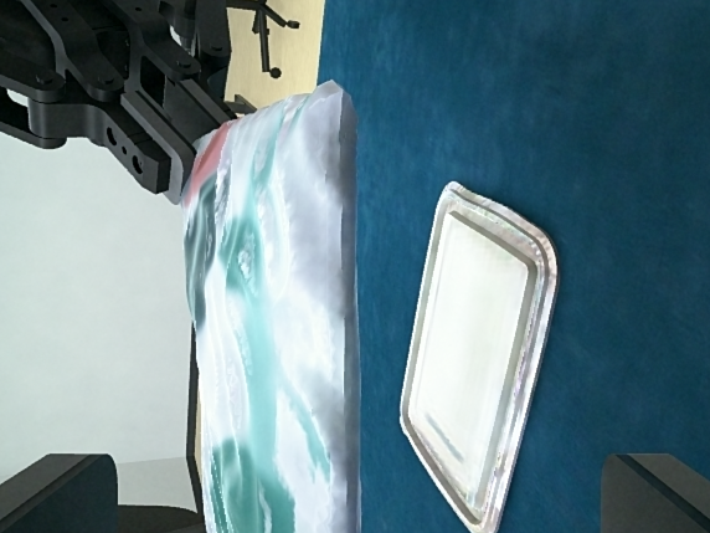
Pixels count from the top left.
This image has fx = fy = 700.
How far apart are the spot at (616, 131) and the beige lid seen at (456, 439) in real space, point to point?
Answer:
Straight line: 19.7 centimeters.
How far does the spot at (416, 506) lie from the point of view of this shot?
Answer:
It's 45.9 centimeters away.
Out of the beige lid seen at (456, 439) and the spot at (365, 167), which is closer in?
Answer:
The closer one is the beige lid seen at (456, 439).
